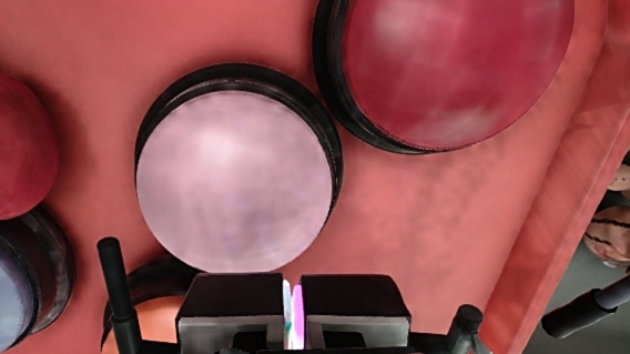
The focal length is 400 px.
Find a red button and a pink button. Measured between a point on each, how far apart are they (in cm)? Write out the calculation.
Red button: pixel (461, 26), depth ≈ 11.8 cm
Pink button: pixel (202, 173), depth ≈ 13.6 cm
Offset across the image ≈ 9.1 cm
Depth offset = 13.6 - 11.8 = 1.8 cm
Straight-line distance = √(offset across the image² + depth offset²) = √(9.1² + 1.8²) = 9.3 cm
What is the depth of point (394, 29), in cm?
12.1
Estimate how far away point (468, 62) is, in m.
0.122
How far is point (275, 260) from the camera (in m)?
0.156
